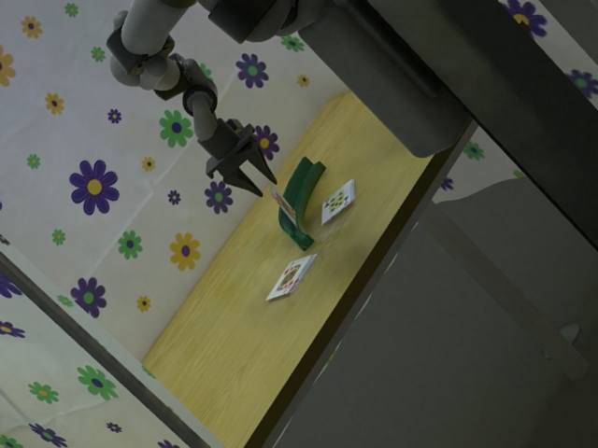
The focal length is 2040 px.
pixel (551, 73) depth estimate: 9.8 ft
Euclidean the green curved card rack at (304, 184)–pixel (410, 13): 2.4 ft
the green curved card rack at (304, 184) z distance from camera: 11.8 ft
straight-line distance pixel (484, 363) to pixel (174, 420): 5.6 ft
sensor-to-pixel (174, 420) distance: 9.1 ft
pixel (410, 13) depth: 9.5 ft
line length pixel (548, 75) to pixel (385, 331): 6.6 ft
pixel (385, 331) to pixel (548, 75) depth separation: 6.4 ft
